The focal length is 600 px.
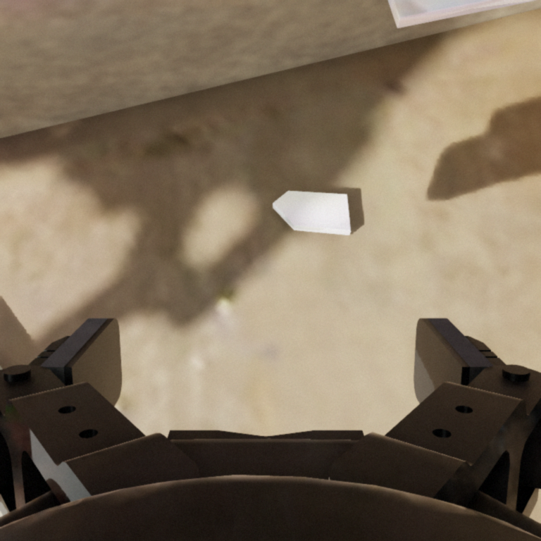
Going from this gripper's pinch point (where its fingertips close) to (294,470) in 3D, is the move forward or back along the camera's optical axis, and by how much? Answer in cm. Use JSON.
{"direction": "back", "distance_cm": 7.9}

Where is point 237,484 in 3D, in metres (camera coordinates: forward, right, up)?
(0.033, -0.002, -0.012)

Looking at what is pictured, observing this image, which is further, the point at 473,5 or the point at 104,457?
the point at 473,5

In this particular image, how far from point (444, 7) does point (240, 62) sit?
119 mm

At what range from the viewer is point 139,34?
0.248 meters

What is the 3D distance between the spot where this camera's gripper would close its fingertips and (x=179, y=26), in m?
0.156

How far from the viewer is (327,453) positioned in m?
0.088

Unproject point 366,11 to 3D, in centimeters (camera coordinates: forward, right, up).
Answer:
(27.3, 4.4, 11.8)

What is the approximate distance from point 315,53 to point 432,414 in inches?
9.59

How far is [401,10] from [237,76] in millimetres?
121

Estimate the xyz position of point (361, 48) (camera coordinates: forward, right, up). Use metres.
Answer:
(0.301, 0.046, 0.111)

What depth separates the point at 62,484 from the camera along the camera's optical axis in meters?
0.072

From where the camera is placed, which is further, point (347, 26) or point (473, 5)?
point (347, 26)

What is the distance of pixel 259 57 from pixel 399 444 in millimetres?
246

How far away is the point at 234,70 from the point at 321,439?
23.4 cm

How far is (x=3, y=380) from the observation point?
111 millimetres

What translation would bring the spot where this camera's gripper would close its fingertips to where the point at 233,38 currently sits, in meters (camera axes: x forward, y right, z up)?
(0.105, -0.016, 0.125)

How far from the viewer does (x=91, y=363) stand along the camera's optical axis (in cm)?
13.4

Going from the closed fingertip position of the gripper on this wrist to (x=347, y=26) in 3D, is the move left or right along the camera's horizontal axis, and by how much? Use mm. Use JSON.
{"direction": "right", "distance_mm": 37}

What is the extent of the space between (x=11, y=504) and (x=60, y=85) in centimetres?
20.9

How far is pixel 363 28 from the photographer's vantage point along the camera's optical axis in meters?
0.285

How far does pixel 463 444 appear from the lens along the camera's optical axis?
7.8 cm

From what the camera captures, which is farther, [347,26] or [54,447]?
[347,26]

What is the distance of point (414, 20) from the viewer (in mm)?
192

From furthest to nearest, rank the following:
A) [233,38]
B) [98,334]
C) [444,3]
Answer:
[233,38] > [444,3] > [98,334]

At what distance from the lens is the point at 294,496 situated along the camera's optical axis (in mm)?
32

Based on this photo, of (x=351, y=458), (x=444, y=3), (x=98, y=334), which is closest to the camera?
(x=351, y=458)
